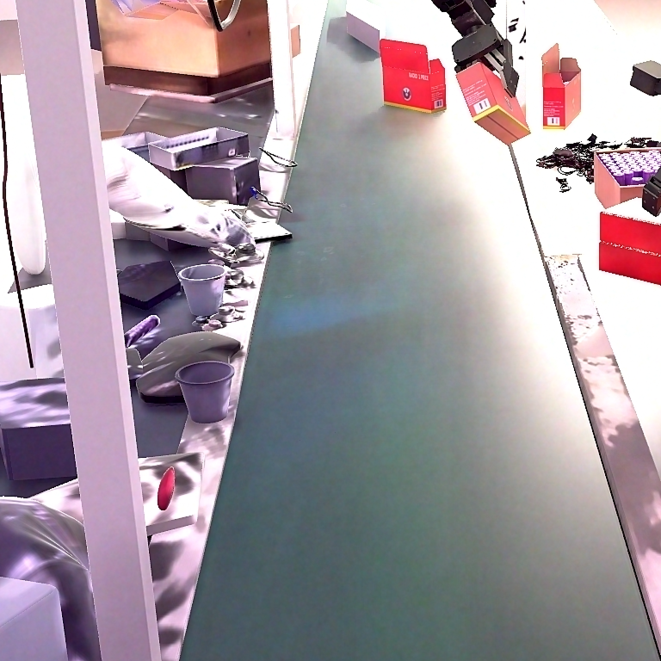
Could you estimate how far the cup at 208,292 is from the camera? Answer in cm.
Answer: 209
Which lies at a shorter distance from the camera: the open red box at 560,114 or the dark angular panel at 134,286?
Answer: dark angular panel
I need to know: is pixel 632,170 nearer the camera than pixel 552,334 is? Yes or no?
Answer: no
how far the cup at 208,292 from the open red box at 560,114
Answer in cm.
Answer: 111
